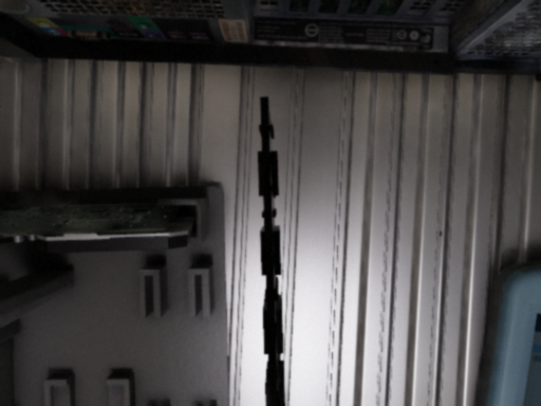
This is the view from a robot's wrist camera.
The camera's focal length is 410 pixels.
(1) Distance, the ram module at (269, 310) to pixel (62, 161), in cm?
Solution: Approx. 30.7 cm.
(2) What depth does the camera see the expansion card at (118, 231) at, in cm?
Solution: Approx. 24.2 cm.
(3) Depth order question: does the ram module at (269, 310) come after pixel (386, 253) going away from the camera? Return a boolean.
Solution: False
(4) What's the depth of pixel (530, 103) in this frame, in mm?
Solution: Approx. 315 mm.
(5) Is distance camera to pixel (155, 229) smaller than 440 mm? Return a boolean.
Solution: True
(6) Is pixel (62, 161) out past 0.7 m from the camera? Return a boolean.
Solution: False
